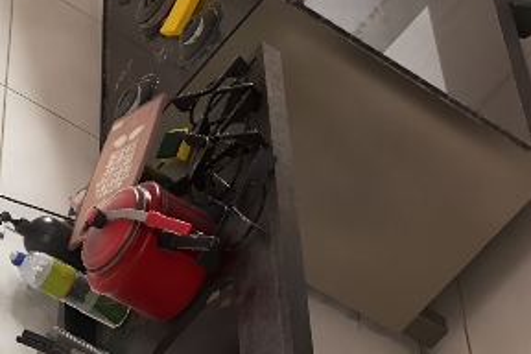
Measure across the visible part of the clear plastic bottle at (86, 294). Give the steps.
Real size ≈ 22.4 cm
Endpoints: (24, 261), (126, 316)
Size in the image = √((126 - 24)² + (316 - 261)²) = 116 px
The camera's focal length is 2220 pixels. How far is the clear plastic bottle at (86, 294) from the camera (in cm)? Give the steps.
Depth = focal length · real size / size in the image = 2220 · 22.4 / 116 = 428.7 cm
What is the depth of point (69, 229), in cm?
424.3
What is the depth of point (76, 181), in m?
4.626
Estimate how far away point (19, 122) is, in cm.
464.5
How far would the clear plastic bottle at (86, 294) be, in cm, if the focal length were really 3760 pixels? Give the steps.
Depth = focal length · real size / size in the image = 3760 · 22.4 / 116 = 726.1 cm
